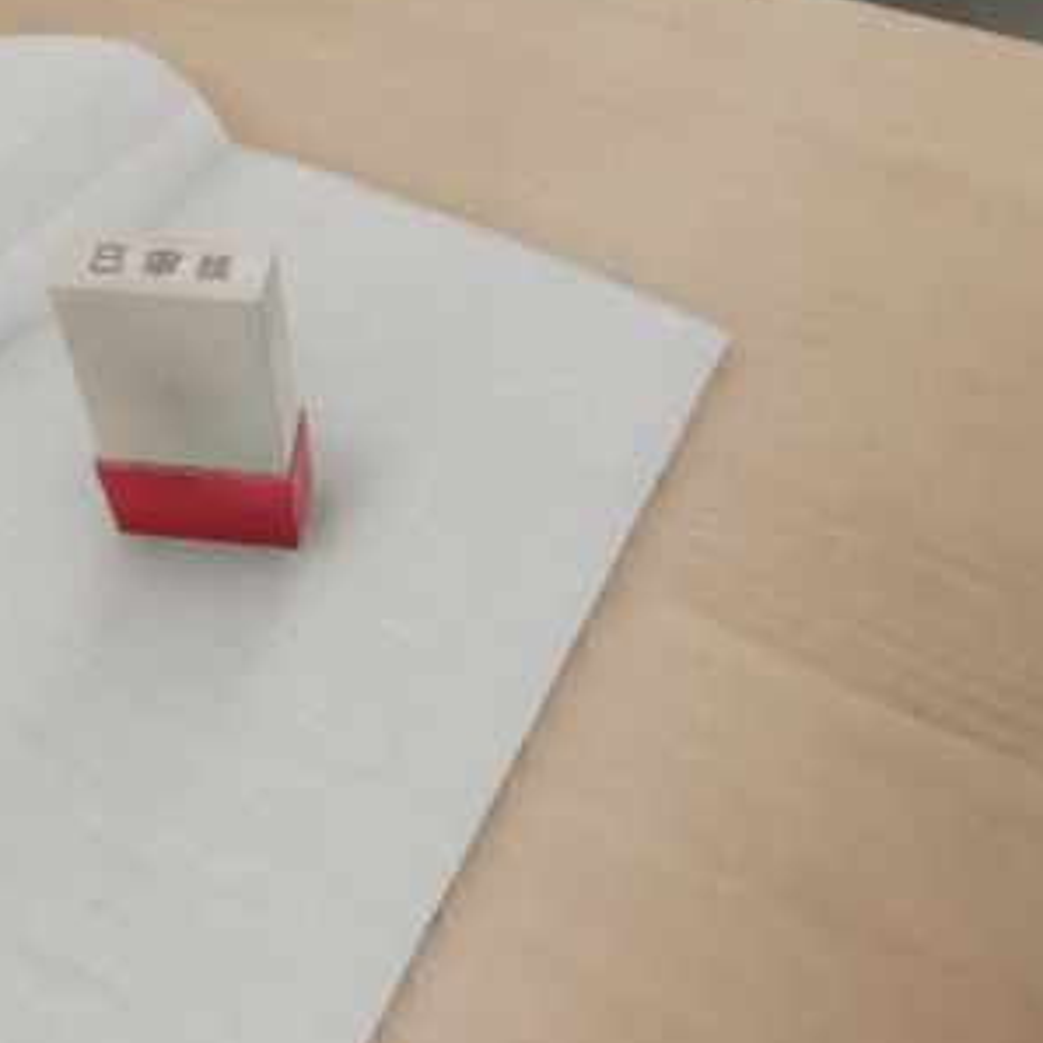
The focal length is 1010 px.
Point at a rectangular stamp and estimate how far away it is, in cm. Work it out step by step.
Location: (155, 337)
Edge pixels: (84, 406), (293, 368)
Size in the image = sqrt((293 - 84)^2 + (406 - 368)^2) = 212 px
Physical size: about 3.7 cm
Distance = focal length * physical size / size in the image = 1010 * 3.7 / 212 = 17.6 cm
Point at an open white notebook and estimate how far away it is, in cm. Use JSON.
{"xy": [197, 831], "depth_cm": 16.7}
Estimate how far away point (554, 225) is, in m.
0.272
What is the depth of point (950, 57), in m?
0.329
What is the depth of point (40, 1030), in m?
0.149
